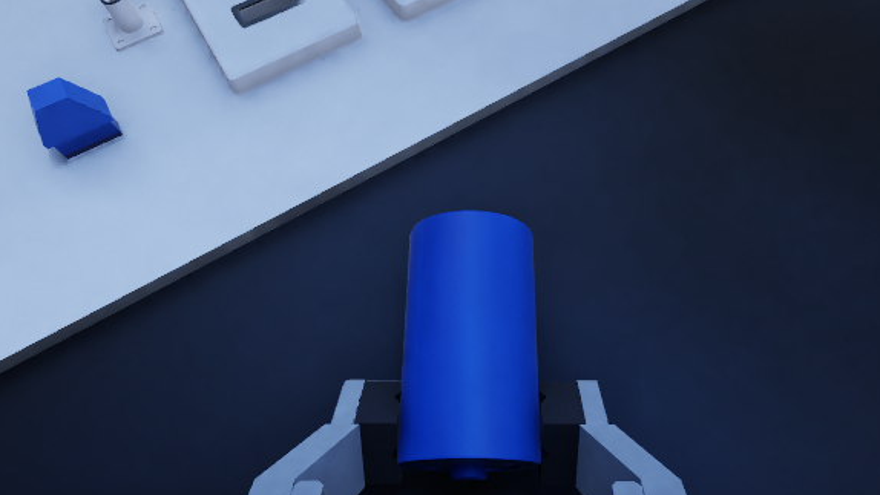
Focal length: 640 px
Operator: will need to grip the large blue cylinder at (454, 380), how wide is it
Robot: Approximately 32 millimetres
Operator: The large blue cylinder at (454, 380): how long?
Robot: Approximately 62 millimetres
Operator: depth from camera for the large blue cylinder at (454, 380)
Robot: Approximately 140 millimetres
